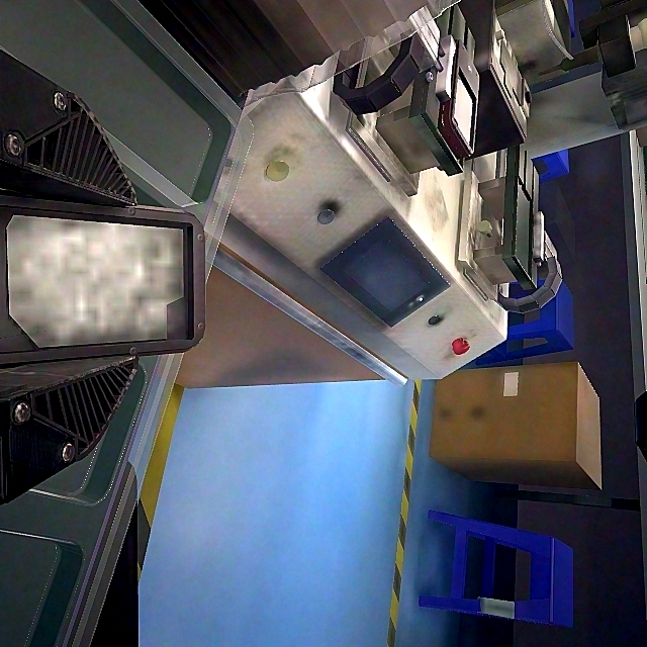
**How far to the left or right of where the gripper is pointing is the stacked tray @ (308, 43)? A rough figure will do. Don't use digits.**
Six centimetres to the right

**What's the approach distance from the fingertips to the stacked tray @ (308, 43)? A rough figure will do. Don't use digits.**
Thirteen centimetres

